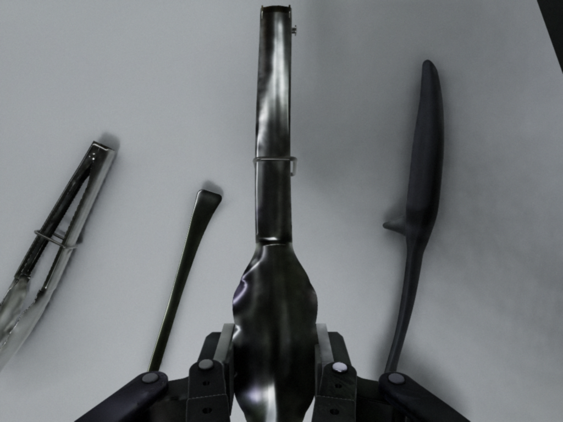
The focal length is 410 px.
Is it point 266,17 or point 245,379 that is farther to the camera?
point 266,17

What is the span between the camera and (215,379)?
137 millimetres

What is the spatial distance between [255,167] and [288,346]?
78 mm

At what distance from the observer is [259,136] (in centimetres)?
18.7

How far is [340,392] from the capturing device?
0.131 metres

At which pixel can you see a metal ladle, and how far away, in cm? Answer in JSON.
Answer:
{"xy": [203, 203], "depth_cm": 32.5}

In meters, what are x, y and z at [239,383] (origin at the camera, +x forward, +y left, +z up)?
(0.165, 0.017, -0.070)

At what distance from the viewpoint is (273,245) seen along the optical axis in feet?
0.572

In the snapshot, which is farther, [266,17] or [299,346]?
[266,17]

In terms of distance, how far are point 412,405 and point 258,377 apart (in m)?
0.063

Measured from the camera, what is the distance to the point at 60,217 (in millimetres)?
332

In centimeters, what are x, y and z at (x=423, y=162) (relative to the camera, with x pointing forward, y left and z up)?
(29.4, -10.2, 3.5)

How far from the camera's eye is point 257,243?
0.179 m

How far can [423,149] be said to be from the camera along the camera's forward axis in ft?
0.968

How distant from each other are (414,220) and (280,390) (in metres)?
0.176

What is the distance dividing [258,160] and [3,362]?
11.20 inches

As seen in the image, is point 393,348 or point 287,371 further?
point 393,348

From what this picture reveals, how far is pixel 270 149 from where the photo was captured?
0.184m

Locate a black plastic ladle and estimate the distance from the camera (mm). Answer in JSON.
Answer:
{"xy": [418, 225], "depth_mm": 293}
